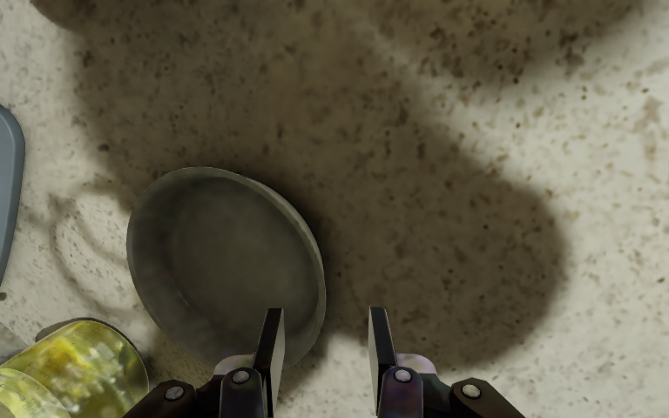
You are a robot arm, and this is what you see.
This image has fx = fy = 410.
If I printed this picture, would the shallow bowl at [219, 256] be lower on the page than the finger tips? No
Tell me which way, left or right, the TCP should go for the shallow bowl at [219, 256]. Left
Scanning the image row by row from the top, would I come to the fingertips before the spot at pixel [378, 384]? Yes
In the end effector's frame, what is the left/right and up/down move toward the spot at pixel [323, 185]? Left 0.003 meters and up 0.039 meters
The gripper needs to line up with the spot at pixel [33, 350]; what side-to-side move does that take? Left 0.211 meters
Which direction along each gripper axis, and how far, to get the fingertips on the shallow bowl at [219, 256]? Left 0.071 meters, down 0.013 meters and forward 0.095 meters
